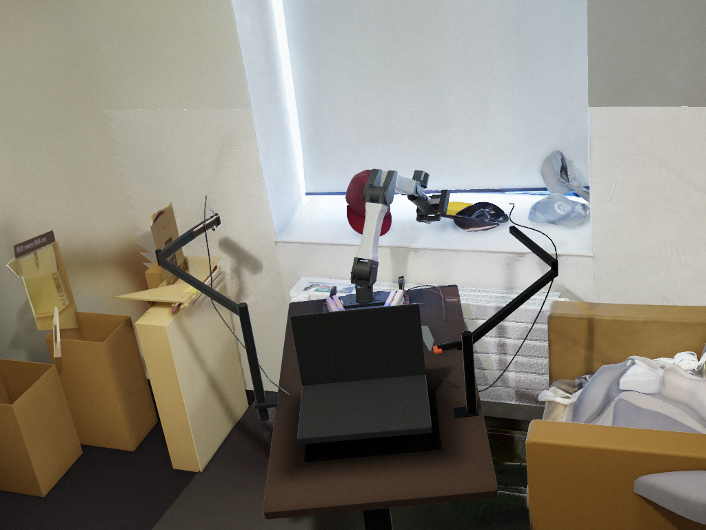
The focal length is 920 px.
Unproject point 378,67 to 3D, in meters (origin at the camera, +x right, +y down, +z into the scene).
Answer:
(0.102, -0.779, 3.661)

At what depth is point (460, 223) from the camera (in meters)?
3.61

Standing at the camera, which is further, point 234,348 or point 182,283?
point 234,348

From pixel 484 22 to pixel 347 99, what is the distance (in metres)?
0.63

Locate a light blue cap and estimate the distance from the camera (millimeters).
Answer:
(543, 208), 3557 millimeters

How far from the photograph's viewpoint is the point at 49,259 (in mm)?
3744

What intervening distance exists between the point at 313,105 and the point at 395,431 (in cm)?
176.1

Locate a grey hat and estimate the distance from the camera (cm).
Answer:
(559, 172), 366.3 cm

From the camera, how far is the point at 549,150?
3680 mm

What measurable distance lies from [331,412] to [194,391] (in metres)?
1.21

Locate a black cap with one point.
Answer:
(469, 221)

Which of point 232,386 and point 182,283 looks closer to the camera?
point 182,283

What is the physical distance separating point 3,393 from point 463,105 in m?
2.24

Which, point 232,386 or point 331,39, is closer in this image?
point 331,39

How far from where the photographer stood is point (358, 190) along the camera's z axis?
11.933ft

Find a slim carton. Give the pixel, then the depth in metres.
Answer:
(187, 359), 3.555 metres

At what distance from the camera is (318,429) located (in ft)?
8.17

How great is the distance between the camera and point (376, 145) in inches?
150.11

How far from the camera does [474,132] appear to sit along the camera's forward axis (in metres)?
3.69

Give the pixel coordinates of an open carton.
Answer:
(74, 344)

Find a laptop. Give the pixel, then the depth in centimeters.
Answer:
(354, 359), 263.7 centimeters

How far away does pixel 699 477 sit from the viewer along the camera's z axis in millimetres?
2504

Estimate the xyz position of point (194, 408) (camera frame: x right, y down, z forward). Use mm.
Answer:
(-620, 564, 3627)
